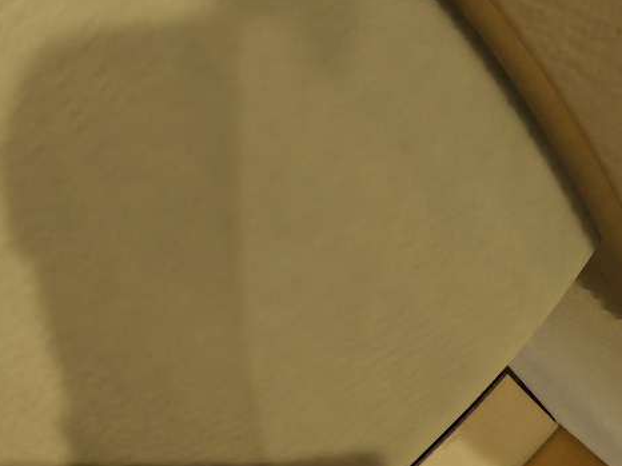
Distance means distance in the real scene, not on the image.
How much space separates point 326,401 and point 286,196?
0.102 feet

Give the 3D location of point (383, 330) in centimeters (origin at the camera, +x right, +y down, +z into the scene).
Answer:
(1.0, 1.4, 6.6)

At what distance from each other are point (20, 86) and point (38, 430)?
47 millimetres

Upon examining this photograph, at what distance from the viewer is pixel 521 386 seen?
420mm

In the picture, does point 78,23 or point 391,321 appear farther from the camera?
point 391,321

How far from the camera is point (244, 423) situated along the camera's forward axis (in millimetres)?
64

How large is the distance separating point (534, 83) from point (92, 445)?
80 mm

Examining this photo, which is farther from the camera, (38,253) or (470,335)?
(470,335)

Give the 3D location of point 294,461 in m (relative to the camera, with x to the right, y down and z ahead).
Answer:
(-0.002, 0.036, 0.068)

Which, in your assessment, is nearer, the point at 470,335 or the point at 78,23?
the point at 78,23

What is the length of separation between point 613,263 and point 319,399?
62mm

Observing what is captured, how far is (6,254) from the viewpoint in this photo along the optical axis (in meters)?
0.048

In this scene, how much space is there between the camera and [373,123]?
0.057m

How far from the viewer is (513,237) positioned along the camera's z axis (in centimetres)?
6.9

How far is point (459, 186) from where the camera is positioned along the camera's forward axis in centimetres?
6.4

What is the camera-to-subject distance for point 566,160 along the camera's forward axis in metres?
0.067

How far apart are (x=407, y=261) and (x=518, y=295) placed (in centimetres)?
2.4

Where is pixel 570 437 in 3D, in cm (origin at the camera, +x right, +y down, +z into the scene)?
(28.0, 21.5, 42.0)

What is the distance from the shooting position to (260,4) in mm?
50

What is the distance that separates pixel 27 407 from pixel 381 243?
0.054m

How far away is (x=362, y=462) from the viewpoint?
0.073 metres
